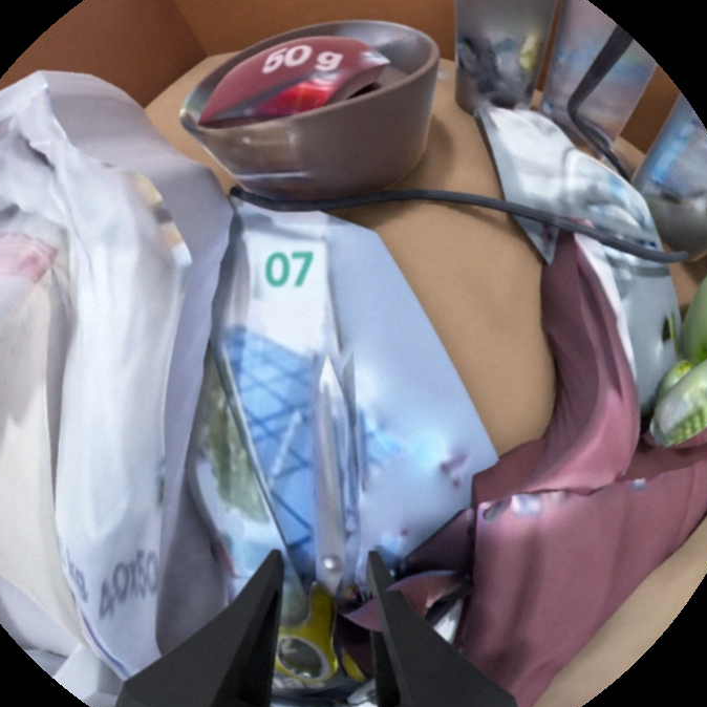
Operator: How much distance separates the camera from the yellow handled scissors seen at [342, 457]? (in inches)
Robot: 4.1 in
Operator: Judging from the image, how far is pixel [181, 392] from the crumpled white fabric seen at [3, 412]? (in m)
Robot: 0.084 m
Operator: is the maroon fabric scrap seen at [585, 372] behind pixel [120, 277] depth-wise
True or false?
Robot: True
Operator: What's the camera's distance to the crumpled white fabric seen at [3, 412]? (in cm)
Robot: 5.4 cm
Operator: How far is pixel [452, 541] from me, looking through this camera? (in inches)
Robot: 3.5 in
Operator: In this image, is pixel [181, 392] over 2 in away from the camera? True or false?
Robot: True
